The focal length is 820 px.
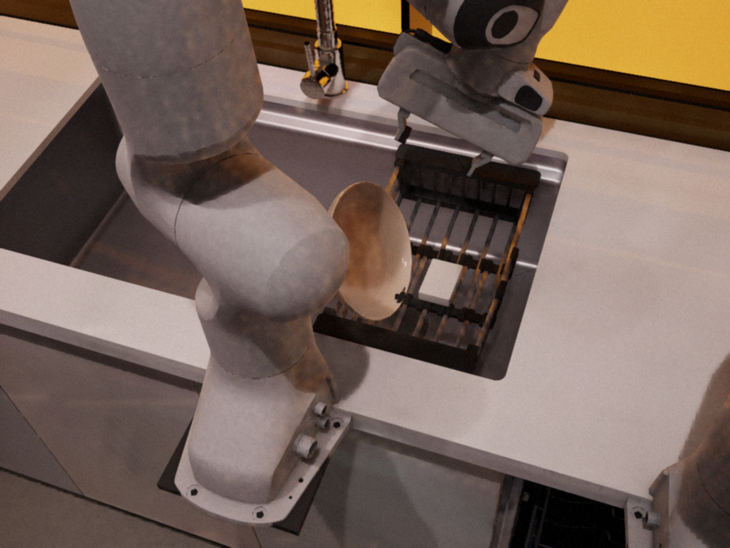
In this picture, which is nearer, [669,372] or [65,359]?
[669,372]

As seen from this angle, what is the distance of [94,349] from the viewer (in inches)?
41.83

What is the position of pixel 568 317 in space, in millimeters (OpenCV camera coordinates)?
(251, 54, 1014)

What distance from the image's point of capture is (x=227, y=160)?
682mm

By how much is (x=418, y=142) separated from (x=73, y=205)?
0.594 meters

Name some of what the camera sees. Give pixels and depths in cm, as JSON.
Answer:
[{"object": "white block", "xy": [447, 277], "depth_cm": 116.6}, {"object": "dishwasher rack", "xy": [540, 491], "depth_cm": 105.6}, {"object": "dish rack", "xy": [430, 351], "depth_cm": 102.0}, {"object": "sink faucet", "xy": [328, 81], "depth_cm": 123.6}]

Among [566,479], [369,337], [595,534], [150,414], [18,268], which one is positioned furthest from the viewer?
[595,534]

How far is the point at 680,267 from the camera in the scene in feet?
3.457

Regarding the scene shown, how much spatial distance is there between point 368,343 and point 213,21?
1.883 feet

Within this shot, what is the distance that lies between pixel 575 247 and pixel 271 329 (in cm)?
49.1

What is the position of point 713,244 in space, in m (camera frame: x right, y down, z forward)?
(0.457, -0.039, 1.075)

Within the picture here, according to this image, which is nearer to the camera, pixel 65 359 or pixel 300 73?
pixel 65 359

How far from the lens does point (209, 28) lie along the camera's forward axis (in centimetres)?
52.5

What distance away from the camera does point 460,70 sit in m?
0.919

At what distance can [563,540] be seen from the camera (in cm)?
152.6

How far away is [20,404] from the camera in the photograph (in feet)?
4.559

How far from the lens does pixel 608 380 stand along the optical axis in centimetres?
95.6

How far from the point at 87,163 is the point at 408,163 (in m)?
0.558
